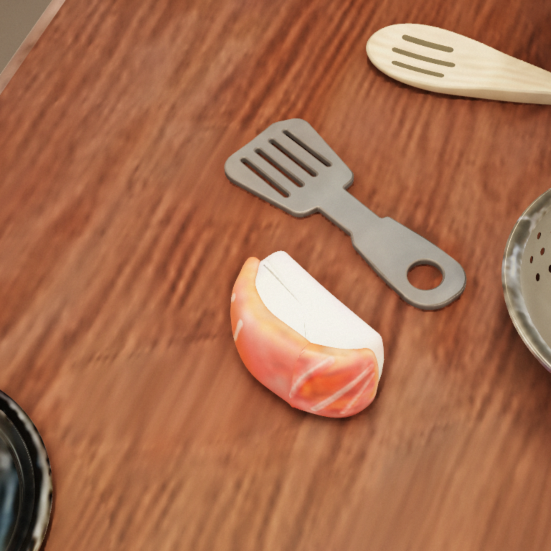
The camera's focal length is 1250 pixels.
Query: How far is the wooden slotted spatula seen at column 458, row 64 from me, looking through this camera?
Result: About 47.9 centimetres.
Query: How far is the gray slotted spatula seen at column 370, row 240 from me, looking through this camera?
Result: About 43.0 centimetres.
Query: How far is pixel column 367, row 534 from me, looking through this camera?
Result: About 36.8 centimetres.
